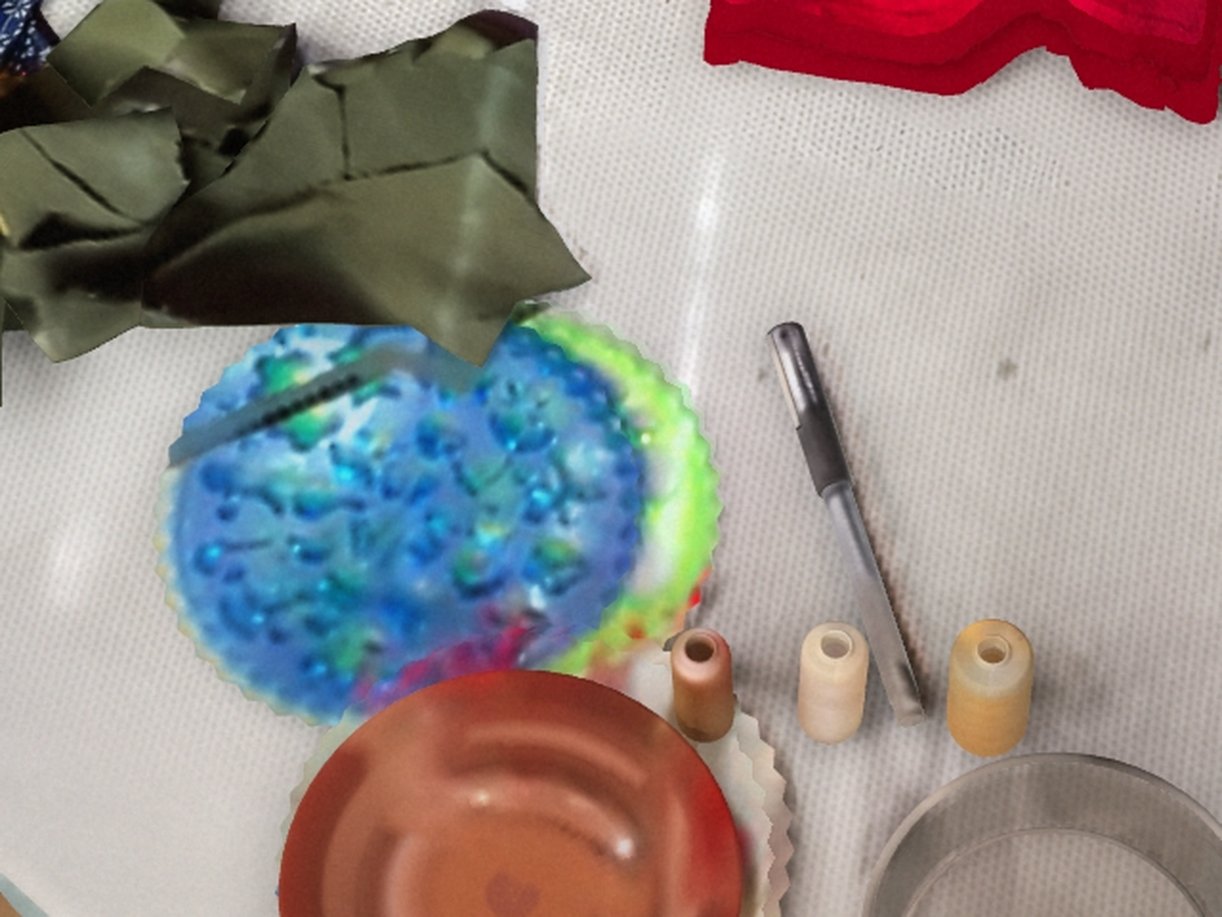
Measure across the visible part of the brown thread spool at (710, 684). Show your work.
Actual span: about 1.9 cm
Edge pixels: (674, 688), (733, 682)
Span in pixels = sqrt((733 - 674)^2 + (688 - 682)^2) = 59 px
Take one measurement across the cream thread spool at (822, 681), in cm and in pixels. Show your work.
Actual span: about 2.0 cm
Edge pixels: (800, 680), (864, 684)
Span in pixels = sqrt((864 - 800)^2 + (684 - 680)^2) = 64 px
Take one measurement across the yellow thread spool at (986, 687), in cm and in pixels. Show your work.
Actual span: about 2.5 cm
Edge pixels: (949, 685), (1030, 690)
Span in pixels = sqrt((1030 - 949)^2 + (690 - 685)^2) = 81 px
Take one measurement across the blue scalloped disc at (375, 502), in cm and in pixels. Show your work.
Actual span: about 16.3 cm
Edge pixels: (162, 581), (616, 413)
Span in pixels = sqrt((616 - 162)^2 + (581 - 413)^2) = 484 px
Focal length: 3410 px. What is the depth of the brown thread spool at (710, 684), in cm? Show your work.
Distance from the camera = focal length * actual span / span in pixels = 3410 * 1.9 / 59 = 109.8 cm
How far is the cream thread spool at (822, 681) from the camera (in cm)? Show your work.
Distance from the camera = focal length * actual span / span in pixels = 3410 * 2.0 / 64 = 106.6 cm
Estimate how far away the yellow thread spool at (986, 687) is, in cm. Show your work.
Distance from the camera = focal length * actual span / span in pixels = 3410 * 2.5 / 81 = 105.2 cm
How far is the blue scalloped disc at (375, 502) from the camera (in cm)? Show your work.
Distance from the camera = focal length * actual span / span in pixels = 3410 * 16.3 / 484 = 114.8 cm
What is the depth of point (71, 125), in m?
1.19
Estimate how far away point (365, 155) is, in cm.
120.5
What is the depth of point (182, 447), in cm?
115.8
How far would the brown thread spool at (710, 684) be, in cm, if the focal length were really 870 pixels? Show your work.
Distance from the camera = focal length * actual span / span in pixels = 870 * 1.9 / 59 = 28.0 cm
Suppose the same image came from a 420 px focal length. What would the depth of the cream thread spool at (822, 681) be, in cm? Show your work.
Distance from the camera = focal length * actual span / span in pixels = 420 * 2.0 / 64 = 13.1 cm
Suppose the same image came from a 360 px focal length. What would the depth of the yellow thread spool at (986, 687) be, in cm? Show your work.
Distance from the camera = focal length * actual span / span in pixels = 360 * 2.5 / 81 = 11.1 cm
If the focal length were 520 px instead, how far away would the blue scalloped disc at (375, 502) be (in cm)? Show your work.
Distance from the camera = focal length * actual span / span in pixels = 520 * 16.3 / 484 = 17.5 cm
